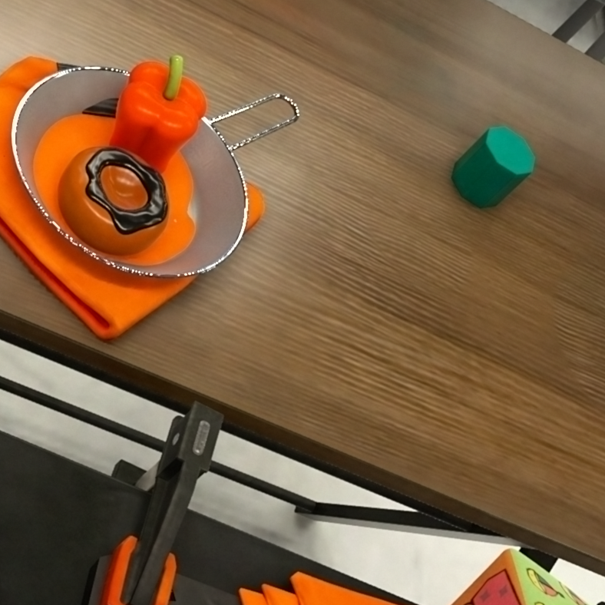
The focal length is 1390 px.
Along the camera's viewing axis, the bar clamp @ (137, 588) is 24.0 inches out.
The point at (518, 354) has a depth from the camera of 34.2 inches.
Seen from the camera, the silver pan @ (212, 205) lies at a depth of 30.3 inches.
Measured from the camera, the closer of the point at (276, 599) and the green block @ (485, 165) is the point at (276, 599).
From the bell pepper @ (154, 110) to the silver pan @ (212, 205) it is 2.9 inches.
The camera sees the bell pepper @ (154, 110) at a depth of 28.3 inches.
